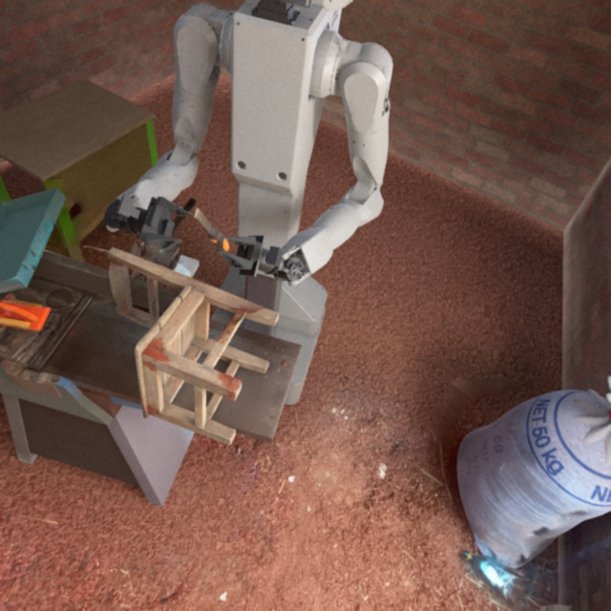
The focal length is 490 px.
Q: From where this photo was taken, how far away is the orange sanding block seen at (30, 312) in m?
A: 1.45
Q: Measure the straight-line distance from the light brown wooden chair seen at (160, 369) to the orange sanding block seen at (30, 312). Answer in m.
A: 0.58
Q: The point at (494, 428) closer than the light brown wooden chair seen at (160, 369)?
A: no
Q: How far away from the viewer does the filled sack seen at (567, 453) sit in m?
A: 1.61
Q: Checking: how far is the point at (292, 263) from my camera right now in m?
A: 1.25
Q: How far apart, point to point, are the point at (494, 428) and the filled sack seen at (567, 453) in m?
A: 0.34
